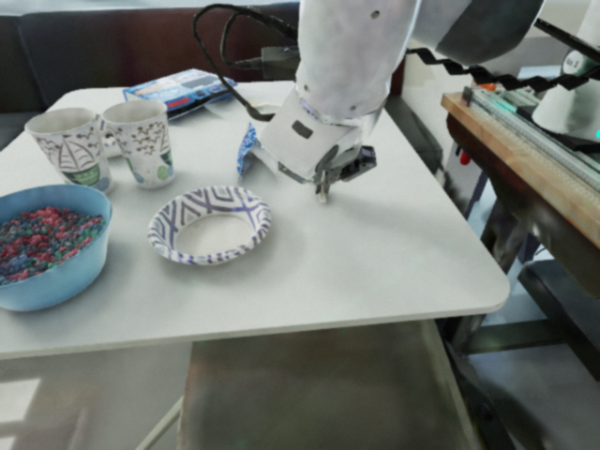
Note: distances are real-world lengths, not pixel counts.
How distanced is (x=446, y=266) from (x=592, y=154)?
44.4cm

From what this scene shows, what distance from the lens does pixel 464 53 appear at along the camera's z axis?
299 millimetres

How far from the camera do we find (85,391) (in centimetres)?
106.2

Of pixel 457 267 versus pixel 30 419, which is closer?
pixel 457 267

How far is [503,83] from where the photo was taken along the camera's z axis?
31.3 cm

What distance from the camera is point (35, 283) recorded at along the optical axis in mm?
336

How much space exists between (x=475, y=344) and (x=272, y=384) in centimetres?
78.4

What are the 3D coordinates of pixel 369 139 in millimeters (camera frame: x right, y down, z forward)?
(136, -166, 687)

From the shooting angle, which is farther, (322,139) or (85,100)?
(85,100)

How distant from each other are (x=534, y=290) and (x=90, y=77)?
5.984ft

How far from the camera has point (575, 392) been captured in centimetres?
105.3

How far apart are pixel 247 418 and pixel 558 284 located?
44.26 inches

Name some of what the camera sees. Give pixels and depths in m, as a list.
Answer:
- snack wrapper (256, 147): 0.625 m
- paper cup (132, 130): 0.486 m
- empty patterned paper bowl (195, 223): 0.493 m

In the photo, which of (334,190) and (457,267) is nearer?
(457,267)

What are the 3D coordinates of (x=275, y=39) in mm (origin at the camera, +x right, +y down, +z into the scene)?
(-97, -726, 1388)

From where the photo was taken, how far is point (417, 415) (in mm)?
592

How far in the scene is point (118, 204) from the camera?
52.8cm

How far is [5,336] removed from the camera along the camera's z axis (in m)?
0.359
